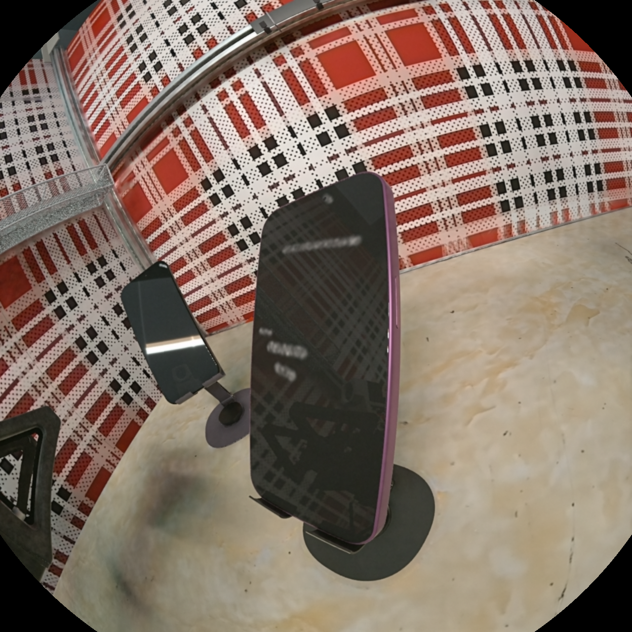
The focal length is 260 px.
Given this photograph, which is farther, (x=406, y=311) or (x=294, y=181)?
(x=294, y=181)

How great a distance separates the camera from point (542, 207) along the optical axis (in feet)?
1.071

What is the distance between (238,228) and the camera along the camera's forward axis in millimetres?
456

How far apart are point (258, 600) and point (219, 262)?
521 millimetres

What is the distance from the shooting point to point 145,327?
0.242 metres

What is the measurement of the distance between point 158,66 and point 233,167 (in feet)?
0.917

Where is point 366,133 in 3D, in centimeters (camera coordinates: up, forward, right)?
(27.9, 33.4, 7.8)

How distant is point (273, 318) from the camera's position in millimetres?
116

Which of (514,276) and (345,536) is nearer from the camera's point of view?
(345,536)

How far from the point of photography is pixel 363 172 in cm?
9.4

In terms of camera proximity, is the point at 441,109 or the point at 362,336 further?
the point at 441,109

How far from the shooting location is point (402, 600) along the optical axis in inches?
2.97

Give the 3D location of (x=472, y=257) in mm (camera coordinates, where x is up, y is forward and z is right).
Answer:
(83, 326, 223)

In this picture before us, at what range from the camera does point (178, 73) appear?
0.915 feet

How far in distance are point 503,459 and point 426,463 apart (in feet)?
0.169

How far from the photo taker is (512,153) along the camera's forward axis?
29.6 centimetres

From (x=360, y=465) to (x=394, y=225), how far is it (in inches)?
3.32
